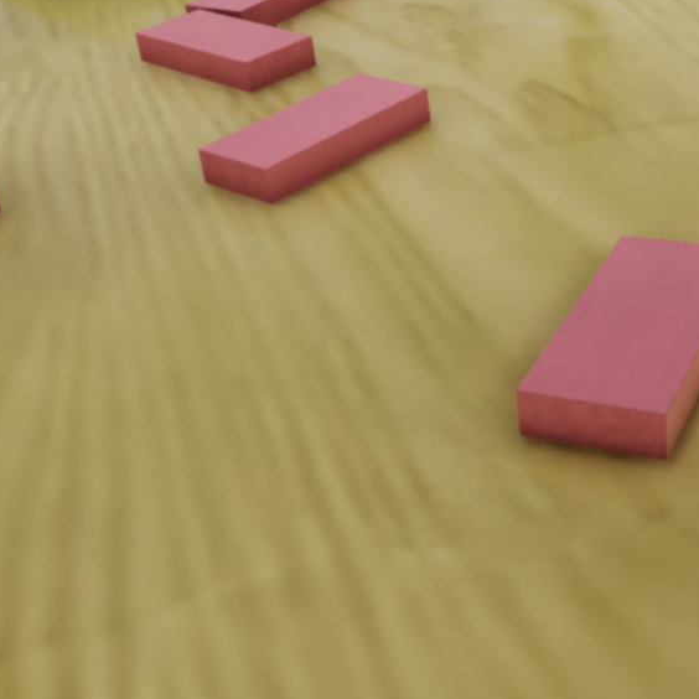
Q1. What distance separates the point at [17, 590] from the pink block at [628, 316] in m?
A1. Approx. 0.089 m.

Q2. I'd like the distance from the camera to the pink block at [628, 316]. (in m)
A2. Approx. 0.184 m.

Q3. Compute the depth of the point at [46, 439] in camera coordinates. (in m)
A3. Approx. 0.191 m.

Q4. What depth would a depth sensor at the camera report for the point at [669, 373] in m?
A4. Approx. 0.170 m.

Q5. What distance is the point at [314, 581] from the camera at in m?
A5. Approx. 0.157 m.

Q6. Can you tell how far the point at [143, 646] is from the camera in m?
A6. Approx. 0.151 m.

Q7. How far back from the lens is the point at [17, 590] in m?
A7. Approx. 0.163 m.

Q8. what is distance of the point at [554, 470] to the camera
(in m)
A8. Approx. 0.168 m.

